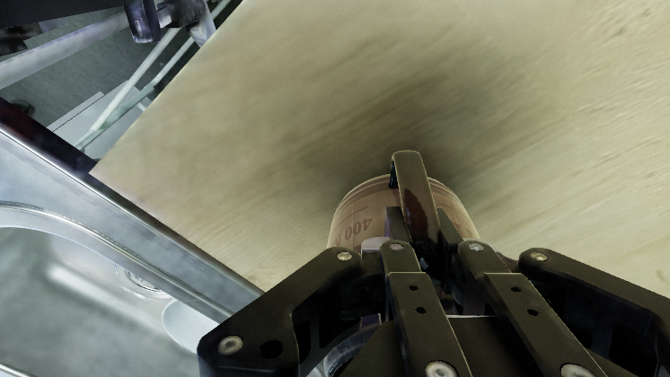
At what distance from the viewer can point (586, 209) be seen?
0.266m

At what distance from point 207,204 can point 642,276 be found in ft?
1.195

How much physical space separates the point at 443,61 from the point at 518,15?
0.044m

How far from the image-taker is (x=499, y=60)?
0.660 feet

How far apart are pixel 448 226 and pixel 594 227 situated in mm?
200

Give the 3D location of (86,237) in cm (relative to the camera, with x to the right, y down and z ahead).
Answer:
(-22.2, 4.1, 32.6)

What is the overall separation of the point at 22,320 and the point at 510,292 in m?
0.703

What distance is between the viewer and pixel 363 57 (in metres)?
0.205

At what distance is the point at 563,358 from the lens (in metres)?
0.073

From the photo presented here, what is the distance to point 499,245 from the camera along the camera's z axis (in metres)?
0.295

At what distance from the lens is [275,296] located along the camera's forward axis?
0.330 feet

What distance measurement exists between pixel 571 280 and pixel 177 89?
0.741 ft

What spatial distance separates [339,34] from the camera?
19.7cm

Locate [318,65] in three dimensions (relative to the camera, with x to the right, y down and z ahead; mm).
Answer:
(-9, -75, 209)

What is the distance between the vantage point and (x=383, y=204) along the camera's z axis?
0.198m

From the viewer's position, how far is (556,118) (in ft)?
0.726

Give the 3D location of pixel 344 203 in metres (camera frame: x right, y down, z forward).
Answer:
(0.006, 0.007, 0.226)
